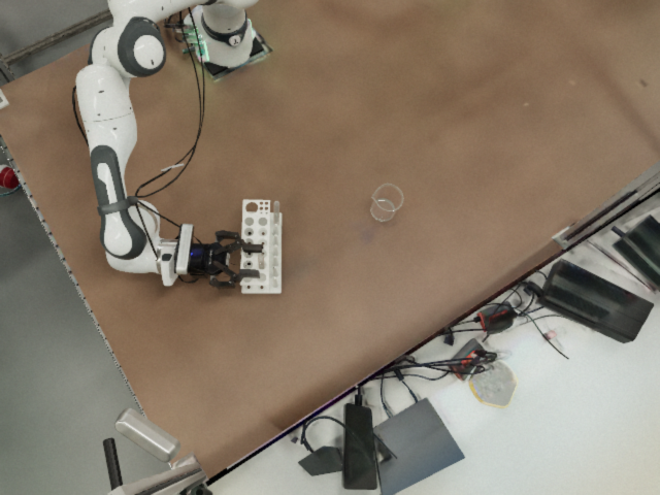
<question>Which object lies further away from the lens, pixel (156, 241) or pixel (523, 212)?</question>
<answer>pixel (523, 212)</answer>
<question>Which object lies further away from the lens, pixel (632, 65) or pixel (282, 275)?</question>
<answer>pixel (632, 65)</answer>
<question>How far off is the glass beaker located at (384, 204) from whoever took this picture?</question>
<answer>approx. 170 cm</answer>
